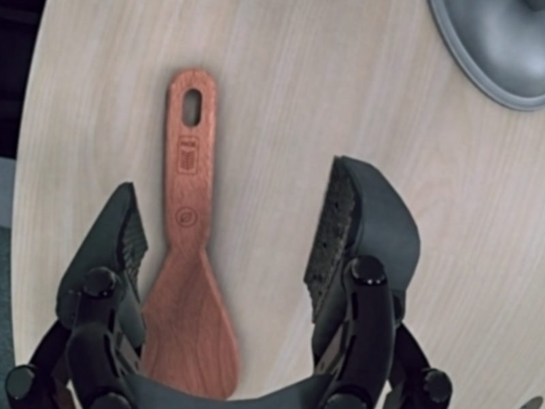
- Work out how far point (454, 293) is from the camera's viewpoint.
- about 23.9 centimeters
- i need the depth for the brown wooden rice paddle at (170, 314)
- about 20.8 centimeters
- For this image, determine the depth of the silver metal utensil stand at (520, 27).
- about 17.6 centimeters
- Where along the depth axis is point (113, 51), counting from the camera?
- about 17.3 centimeters
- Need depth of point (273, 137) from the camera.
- about 19.6 centimeters
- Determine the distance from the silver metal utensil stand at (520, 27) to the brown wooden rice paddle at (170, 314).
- about 28.4 centimeters
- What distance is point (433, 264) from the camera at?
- about 23.0 centimeters
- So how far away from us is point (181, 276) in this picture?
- about 20.2 centimeters
